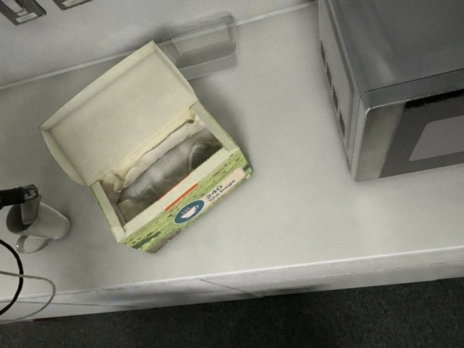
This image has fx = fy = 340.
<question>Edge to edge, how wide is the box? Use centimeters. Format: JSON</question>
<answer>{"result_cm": 24.8}</answer>
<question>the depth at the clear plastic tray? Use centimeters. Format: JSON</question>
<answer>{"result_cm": 82.8}</answer>
